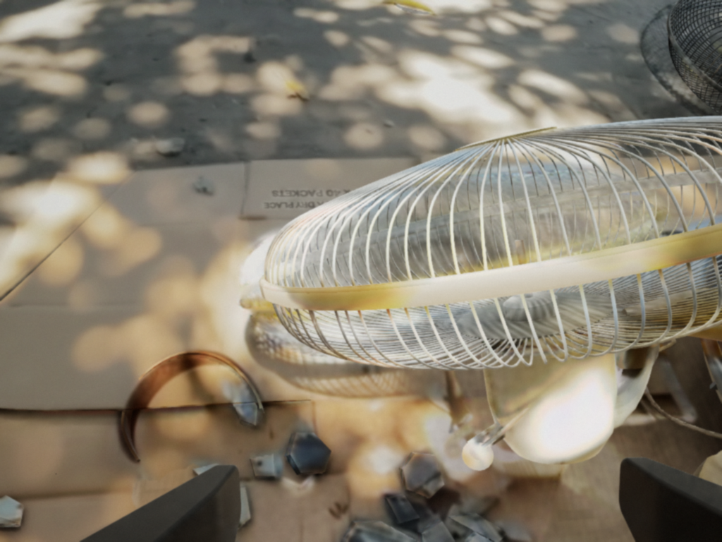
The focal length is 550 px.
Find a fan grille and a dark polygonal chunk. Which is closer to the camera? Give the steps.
Fan grille: pixel (551, 358), depth ~ 46.6 cm
Dark polygonal chunk: pixel (298, 450), depth ~ 57.3 cm
Compare the depths: 46.6 < 57.3
Closer: fan grille
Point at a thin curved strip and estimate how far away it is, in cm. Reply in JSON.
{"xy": [248, 381], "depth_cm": 62.1}
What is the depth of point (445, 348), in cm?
33.0
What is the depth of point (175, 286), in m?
0.72
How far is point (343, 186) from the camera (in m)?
0.84
